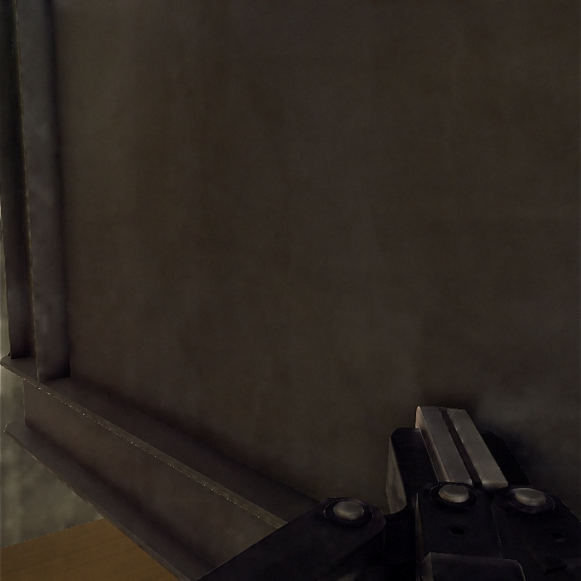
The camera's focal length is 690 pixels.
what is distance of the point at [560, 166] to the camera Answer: 13.9 centimeters
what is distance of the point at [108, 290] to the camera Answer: 31.9 centimeters
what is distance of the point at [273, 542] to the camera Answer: 10.3 centimeters
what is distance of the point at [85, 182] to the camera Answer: 32.9 centimeters
